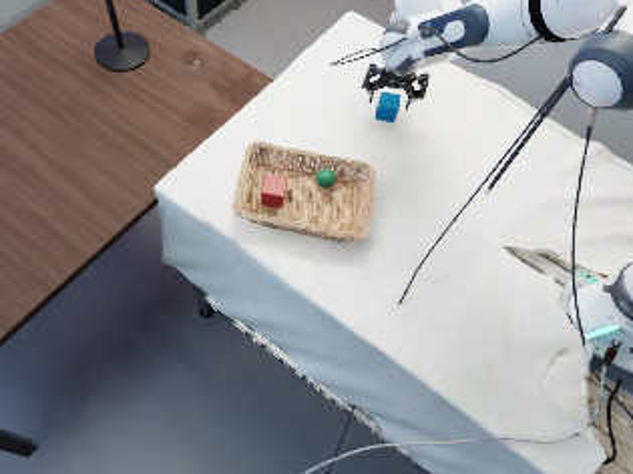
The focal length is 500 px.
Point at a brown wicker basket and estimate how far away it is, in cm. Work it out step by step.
Pixel: (346, 193)
Edge pixels: (237, 178), (373, 206)
Size in the image = sqrt((373 - 237)^2 + (206 - 178)^2) = 139 px
Real size ≈ 30.0 cm
Distance = focal length * real size / size in the image = 500 * 30.0 / 139 = 107.9 cm
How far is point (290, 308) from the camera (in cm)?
112.9
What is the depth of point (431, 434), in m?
1.117
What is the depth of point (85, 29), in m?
1.412
